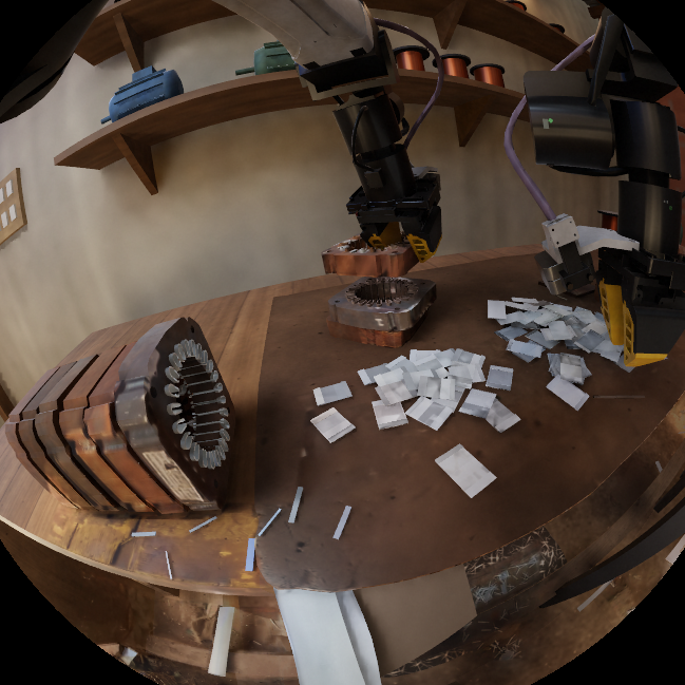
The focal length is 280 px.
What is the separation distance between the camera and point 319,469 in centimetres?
20.4

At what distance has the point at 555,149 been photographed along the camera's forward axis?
0.380 ft

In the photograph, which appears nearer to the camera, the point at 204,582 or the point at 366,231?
the point at 204,582

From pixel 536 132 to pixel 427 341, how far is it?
0.261 meters

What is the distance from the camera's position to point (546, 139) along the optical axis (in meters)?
0.114

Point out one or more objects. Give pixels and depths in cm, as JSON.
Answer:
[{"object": "brown stator", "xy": [337, 255], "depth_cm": 31.9}, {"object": "white sheet", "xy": [333, 634], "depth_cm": 9.8}, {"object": "white strip", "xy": [224, 614], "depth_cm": 48.8}]

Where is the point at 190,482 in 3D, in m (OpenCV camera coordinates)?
(-0.095, 0.090, 0.144)

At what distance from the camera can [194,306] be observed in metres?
0.623

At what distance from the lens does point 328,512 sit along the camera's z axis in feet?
0.557

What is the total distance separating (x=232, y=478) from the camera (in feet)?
0.674

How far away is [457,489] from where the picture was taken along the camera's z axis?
6.60 inches

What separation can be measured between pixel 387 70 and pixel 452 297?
13.92 inches

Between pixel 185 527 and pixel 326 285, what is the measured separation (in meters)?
0.515

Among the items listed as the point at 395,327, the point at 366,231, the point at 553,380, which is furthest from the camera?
the point at 395,327

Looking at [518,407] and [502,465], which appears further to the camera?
[518,407]

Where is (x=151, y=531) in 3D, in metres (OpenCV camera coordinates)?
(-0.153, 0.156, 0.155)

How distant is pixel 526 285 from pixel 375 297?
292 millimetres

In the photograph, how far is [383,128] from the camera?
19.7 centimetres
